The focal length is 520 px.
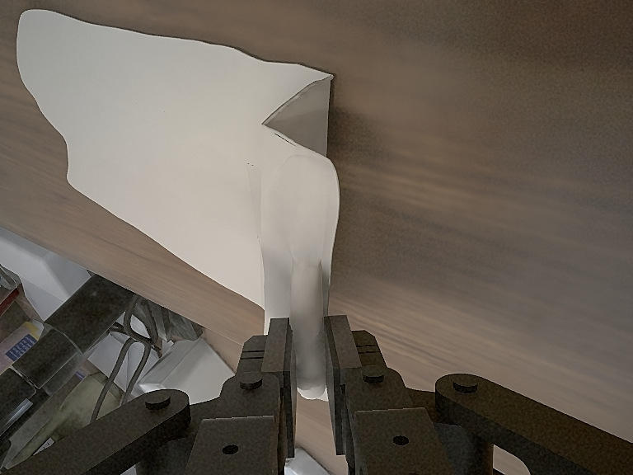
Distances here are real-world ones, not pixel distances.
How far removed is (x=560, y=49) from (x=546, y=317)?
97 mm

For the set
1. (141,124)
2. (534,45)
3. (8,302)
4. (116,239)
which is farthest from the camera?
(8,302)

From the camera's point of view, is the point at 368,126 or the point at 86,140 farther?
the point at 86,140

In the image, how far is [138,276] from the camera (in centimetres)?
38.8

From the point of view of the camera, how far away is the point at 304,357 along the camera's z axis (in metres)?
0.146

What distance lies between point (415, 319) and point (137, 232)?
195mm

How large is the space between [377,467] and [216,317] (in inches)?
11.49

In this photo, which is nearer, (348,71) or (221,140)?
(348,71)

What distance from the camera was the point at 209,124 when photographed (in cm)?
20.8

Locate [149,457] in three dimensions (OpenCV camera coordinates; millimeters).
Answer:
(-32, 42, 100)

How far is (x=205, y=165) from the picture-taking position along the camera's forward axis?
0.229 metres

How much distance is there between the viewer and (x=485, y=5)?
12.8 centimetres

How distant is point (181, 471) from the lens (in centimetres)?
10.2

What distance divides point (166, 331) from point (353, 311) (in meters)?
0.352

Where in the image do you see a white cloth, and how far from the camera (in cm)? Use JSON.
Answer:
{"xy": [232, 126], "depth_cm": 20.1}

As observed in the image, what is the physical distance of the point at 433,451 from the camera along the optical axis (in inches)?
3.06

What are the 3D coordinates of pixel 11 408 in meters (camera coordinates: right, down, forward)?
(-0.258, 0.145, 0.443)

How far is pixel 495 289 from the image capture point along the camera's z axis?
0.189m
